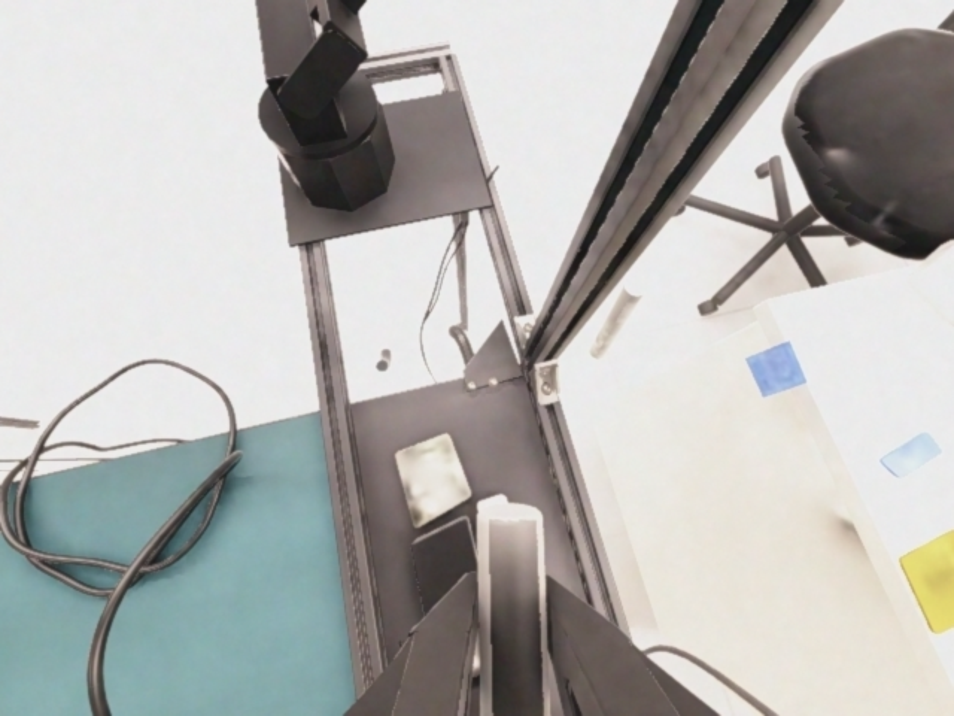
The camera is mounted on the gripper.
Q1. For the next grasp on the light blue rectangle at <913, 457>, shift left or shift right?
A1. Right

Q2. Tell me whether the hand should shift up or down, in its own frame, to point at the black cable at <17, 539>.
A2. Down

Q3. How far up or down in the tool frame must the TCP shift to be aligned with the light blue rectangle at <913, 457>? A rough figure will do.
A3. 9 cm down

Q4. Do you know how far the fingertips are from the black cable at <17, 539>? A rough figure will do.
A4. About 38 cm

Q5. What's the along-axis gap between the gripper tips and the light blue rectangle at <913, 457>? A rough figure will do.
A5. About 22 cm

